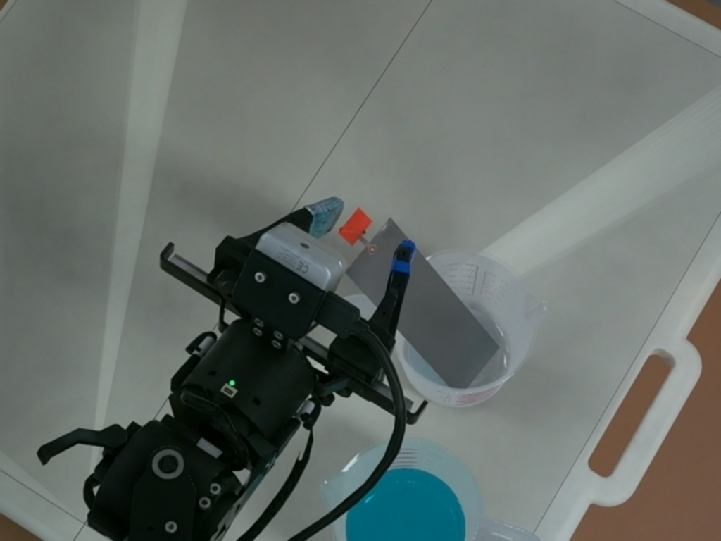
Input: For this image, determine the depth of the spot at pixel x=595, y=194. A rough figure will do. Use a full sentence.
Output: The spot at pixel x=595, y=194 has a depth from the camera of 1.12m.
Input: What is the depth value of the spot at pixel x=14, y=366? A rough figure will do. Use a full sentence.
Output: Looking through the camera, the spot at pixel x=14, y=366 is about 1.08m away.
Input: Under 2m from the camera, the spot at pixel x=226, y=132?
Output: yes
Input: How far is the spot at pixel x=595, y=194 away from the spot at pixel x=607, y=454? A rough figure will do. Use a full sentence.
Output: As the crow flies, the spot at pixel x=595, y=194 to the spot at pixel x=607, y=454 is 0.27m.
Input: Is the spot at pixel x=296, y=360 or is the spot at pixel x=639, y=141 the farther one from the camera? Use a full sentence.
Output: From the camera's viewpoint, the farther of the spot at pixel x=296, y=360 and the spot at pixel x=639, y=141 is the spot at pixel x=639, y=141.
